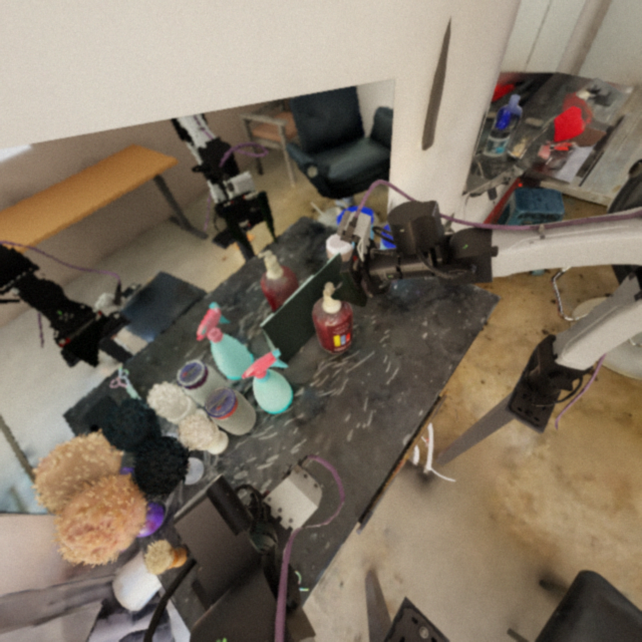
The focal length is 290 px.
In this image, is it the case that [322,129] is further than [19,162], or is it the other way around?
[322,129]

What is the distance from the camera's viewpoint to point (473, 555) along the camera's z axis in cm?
129.3

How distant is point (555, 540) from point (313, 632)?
163.9 cm

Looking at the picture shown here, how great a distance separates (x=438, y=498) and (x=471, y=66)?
172.7cm

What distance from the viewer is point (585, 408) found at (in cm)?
156.9

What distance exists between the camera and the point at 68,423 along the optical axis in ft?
1.409

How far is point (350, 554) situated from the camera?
135.5 centimetres

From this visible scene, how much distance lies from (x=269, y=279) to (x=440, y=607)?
153.8 centimetres

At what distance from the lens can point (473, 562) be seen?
4.199 feet

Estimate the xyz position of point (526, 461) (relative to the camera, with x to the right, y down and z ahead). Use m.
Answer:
(1.032, 0.709, 1.468)

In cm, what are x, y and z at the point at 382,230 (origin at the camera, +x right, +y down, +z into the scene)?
(10.3, -15.2, 48.8)

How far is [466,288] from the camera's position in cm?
87.0

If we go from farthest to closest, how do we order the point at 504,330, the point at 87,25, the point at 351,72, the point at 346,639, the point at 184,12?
the point at 504,330 > the point at 346,639 > the point at 351,72 > the point at 184,12 > the point at 87,25

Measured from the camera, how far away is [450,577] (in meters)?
1.263

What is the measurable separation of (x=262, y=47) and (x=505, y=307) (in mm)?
2111

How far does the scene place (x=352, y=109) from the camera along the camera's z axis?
574 mm

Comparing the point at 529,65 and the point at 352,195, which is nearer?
the point at 352,195
